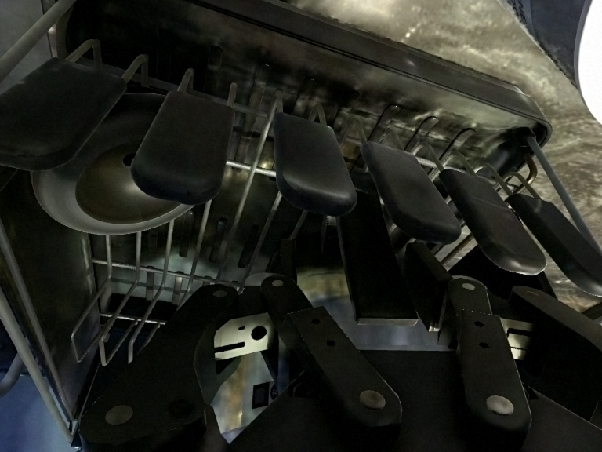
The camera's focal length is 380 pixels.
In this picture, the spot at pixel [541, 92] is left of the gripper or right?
right
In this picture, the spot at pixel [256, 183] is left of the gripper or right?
left
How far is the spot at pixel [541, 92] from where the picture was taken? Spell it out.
twenty-seven centimetres
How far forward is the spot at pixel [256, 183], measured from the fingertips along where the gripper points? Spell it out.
fifteen centimetres
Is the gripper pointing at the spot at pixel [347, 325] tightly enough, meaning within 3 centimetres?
no
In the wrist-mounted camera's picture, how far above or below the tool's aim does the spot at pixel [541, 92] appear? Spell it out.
up by seven centimetres
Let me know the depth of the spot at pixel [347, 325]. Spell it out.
twenty centimetres
